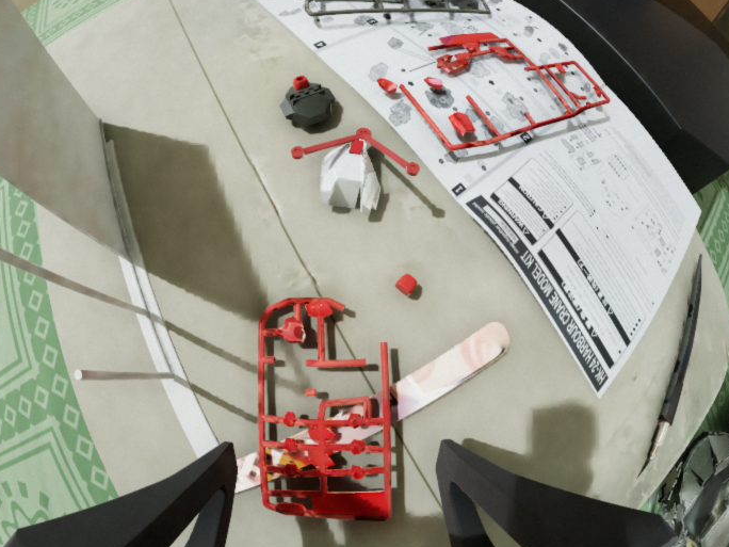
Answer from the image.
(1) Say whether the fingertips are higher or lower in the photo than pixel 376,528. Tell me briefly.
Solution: The fingertips are higher in the photo.
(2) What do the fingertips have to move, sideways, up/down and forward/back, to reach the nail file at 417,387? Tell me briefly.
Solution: Estimate: 0.032 m right, 0.008 m up and 0.031 m forward.
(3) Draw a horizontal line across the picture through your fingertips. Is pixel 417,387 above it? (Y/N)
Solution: Y.
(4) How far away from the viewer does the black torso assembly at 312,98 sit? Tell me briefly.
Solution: 0.161 m from the camera.
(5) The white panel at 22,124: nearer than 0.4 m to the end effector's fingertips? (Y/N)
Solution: Y
